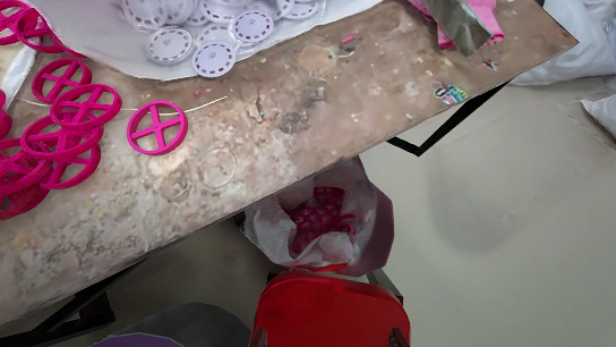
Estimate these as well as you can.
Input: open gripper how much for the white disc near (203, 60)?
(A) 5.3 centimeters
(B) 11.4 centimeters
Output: A
